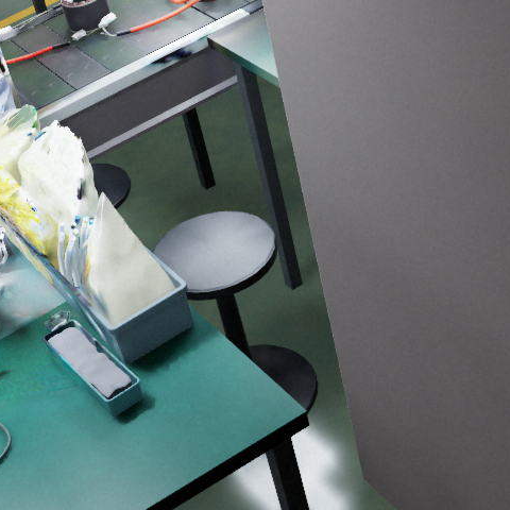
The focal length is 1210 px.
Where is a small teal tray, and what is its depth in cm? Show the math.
Position in the image: (125, 400)
Edge pixels: (78, 382), (109, 351)
Apparent size = sqrt((109 - 78)**2 + (382 - 351)**2) = 44 px
Real size ~ 7.5 cm
Distance from the camera = focal length * real size / apparent size = 1210 * 7.5 / 44 = 206.2 cm
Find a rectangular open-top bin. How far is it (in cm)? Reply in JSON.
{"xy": [174, 313], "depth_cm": 206.7}
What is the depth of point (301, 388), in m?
3.020
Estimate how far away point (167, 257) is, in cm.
281.4
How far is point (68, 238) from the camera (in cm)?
225.5
